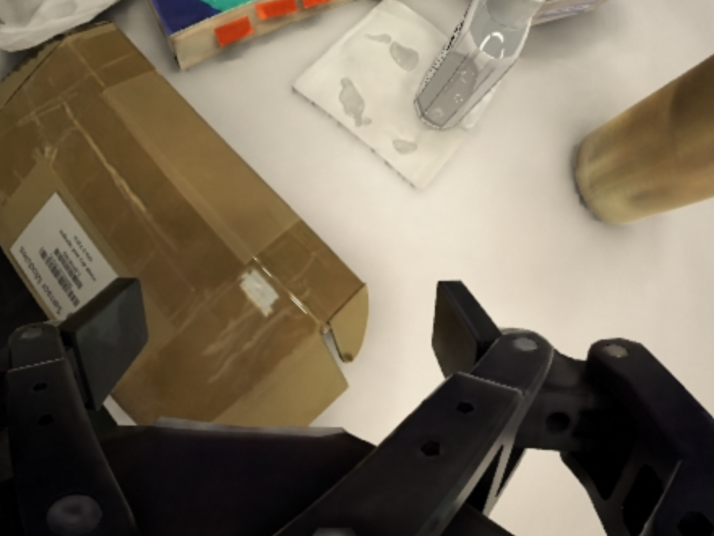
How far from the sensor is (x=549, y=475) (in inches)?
12.26

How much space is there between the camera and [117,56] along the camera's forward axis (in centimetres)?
22.7

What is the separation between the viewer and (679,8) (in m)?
0.408

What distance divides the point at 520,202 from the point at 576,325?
11.1 centimetres

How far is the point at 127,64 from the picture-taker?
229 mm

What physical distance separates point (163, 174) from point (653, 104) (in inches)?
12.54

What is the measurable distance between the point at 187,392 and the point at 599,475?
20.5 centimetres

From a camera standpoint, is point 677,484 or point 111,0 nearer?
point 677,484

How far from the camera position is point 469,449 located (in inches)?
1.86

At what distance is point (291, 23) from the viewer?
1.000 ft

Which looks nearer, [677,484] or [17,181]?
[677,484]

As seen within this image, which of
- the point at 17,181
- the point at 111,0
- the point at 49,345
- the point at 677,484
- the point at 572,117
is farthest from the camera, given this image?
the point at 572,117

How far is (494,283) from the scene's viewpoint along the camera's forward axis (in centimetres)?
31.5

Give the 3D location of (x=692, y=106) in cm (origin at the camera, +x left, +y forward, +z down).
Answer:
(-20.9, 20.2, -9.1)

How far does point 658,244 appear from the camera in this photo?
0.351m

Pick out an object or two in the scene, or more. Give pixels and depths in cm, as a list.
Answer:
- white napkin [359, 83]: 30.9 cm
- crumpled white paper [8, 13]: 23.6 cm
- soap dispenser [500, 23]: 21.2 cm

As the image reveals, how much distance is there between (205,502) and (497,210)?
0.311m

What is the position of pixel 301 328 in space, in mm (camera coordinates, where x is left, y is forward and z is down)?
(29, 227, 32)
